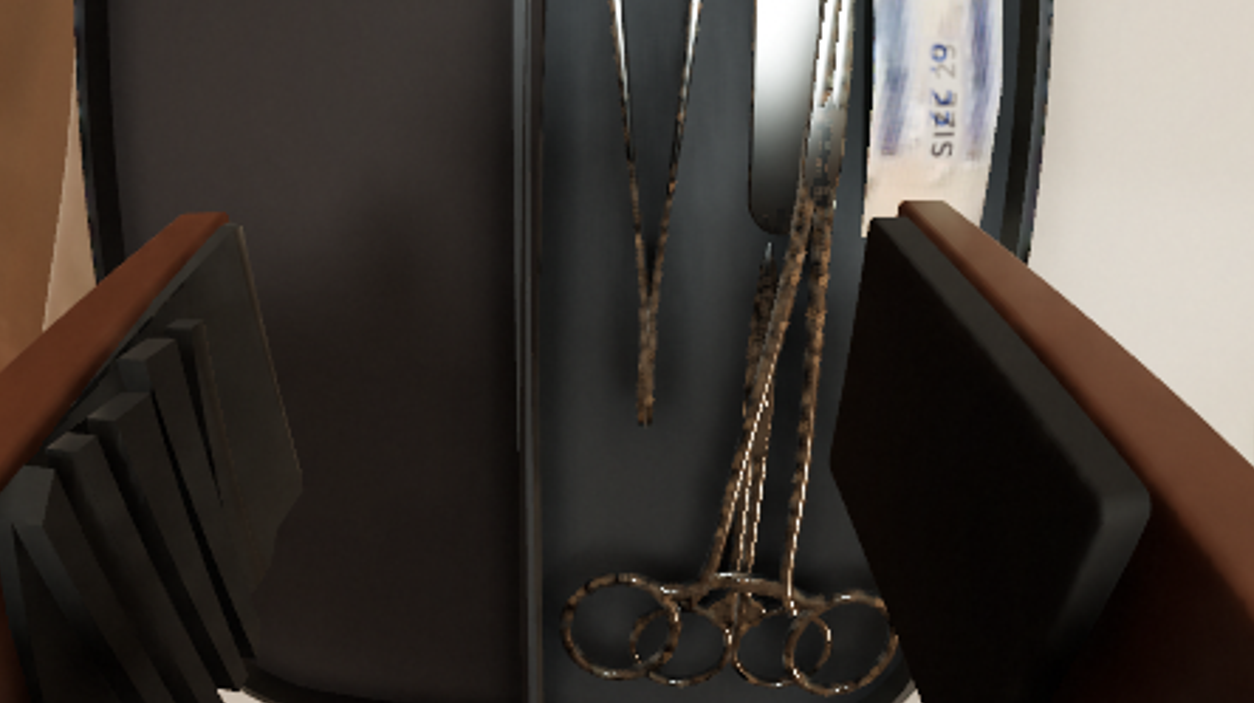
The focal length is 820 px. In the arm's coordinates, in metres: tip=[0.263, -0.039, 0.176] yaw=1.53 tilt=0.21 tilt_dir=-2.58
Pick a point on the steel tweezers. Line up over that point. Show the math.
Steel tweezers: at (687, 55)
Going straight down, the gripper lands at: (620, 183)
Error right in the picture ≈ 0.012 m
Error up in the picture ≈ 0.024 m
Picture right, in the arm's axes = (cos(yaw), sin(yaw)) = (cos(1.53), sin(1.53)) = (0.041, 0.999)
Picture up, in the arm's axes = (-sin(yaw), cos(yaw)) = (-0.999, 0.041)
Move = error right × picture right + error up × picture up = 0.012 × (0.041, 0.999) + 0.024 × (-0.999, 0.041) = (-0.023, 0.013) m
Target = tip + move = (0.263, -0.039) + (-0.023, 0.013) = (0.240, -0.026) m
Length of the move = √((-0.023)² + 0.013²) = 0.026 m
Lined up before moving (within 0.02 m)? 0.026 ≥ 0.02, so no
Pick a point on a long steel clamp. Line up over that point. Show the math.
Long steel clamp: at (840, 4)
Going straight down, the gripper lands at: (620, 183)
Error right in the picture ≈ 0.039 m
Error up in the picture ≈ 0.034 m
Picture right, in the arm's axes = (cos(yaw), sin(yaw)) = (cos(1.53), sin(1.53)) = (0.041, 0.999)
Picture up, in the arm's axes = (-sin(yaw), cos(yaw)) = (-0.999, 0.041)
Move = error right × picture right + error up × picture up = 0.039 × (0.041, 0.999) + 0.034 × (-0.999, 0.041) = (-0.032, 0.040) m
Target = tip + move = (0.263, -0.039) + (-0.032, 0.040) = (0.231, 0.001) m
Length of the move = √((-0.032)² + 0.040²) = 0.051 m
Lined up before moving (within 0.02 m)? 0.051 ≥ 0.02, so no
